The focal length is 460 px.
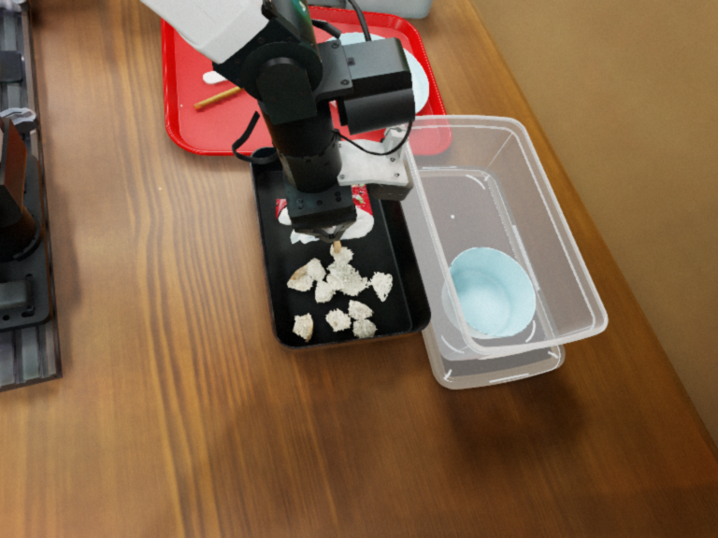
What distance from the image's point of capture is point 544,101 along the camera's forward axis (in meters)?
0.789

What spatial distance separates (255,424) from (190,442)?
6.5cm

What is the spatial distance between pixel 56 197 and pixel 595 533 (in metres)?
0.733

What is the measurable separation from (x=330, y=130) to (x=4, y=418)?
15.98 inches

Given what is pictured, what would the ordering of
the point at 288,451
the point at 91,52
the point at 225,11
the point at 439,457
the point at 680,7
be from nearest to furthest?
the point at 225,11 → the point at 288,451 → the point at 439,457 → the point at 680,7 → the point at 91,52

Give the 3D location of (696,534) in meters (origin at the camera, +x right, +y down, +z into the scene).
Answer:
(0.410, 0.323, 0.550)

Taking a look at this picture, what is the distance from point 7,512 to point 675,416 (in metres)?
0.762

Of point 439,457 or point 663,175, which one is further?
point 663,175

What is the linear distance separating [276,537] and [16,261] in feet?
1.231

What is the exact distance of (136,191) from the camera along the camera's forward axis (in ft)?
1.893

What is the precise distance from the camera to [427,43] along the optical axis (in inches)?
32.60

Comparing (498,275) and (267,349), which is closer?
(267,349)

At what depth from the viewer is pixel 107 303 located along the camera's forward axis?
513mm

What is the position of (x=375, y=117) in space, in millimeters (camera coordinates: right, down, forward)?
(14, -127, 387)

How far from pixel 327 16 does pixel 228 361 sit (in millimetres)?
594

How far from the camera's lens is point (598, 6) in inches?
26.02

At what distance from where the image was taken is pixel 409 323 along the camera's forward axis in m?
0.580

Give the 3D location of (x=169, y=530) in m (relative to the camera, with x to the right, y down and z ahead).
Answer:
(-0.175, 0.243, 0.438)

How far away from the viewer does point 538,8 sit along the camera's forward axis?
76.6 cm

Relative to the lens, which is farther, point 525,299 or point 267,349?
point 525,299

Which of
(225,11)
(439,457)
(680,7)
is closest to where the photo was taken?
(225,11)

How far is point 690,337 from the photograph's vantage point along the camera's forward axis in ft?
2.025

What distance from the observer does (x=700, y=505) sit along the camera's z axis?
567 mm
